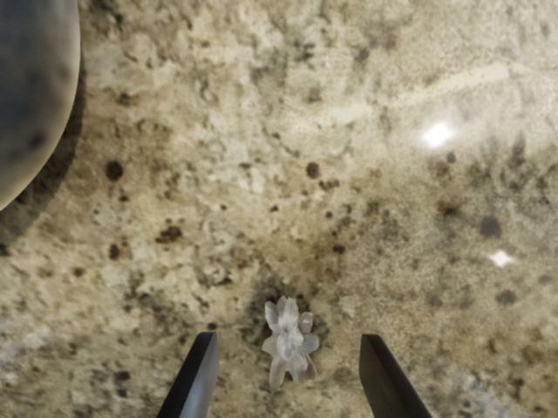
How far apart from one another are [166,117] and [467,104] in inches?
5.18

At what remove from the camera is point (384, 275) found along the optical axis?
0.282ft

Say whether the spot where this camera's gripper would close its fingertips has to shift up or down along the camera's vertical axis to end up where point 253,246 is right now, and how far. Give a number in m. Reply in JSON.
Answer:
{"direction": "up", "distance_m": 0.040}

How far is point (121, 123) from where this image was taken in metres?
0.072

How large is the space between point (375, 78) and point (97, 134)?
4.76 inches

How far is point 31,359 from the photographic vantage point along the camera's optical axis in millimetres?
88

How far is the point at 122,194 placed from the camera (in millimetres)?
77

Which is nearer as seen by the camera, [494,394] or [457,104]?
[457,104]

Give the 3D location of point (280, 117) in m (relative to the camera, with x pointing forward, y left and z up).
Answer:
(0.074, -0.001, 0.040)

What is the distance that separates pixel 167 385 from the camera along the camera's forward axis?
0.092 metres

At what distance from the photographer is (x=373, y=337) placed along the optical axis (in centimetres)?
6.4

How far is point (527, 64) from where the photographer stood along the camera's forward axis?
0.240 ft

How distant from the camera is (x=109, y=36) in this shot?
0.221 feet

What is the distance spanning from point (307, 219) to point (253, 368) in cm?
8.7

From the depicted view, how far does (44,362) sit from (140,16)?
17.1cm

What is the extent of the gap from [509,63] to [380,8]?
0.061m

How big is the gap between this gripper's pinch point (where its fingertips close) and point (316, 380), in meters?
0.046

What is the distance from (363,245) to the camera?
0.273 ft

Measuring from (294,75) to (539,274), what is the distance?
15.8cm

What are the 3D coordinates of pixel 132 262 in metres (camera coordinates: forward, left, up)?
(0.081, 0.070, -0.026)

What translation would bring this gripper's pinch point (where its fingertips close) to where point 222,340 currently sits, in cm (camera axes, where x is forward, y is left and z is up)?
(1.6, 3.4, -1.1)

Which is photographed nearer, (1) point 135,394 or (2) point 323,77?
(2) point 323,77

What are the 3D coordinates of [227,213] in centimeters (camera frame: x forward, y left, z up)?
(7.9, 2.4, -0.2)

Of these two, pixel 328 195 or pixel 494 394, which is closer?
pixel 328 195

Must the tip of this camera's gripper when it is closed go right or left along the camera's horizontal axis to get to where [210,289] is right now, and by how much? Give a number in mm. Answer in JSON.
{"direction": "left", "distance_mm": 38}
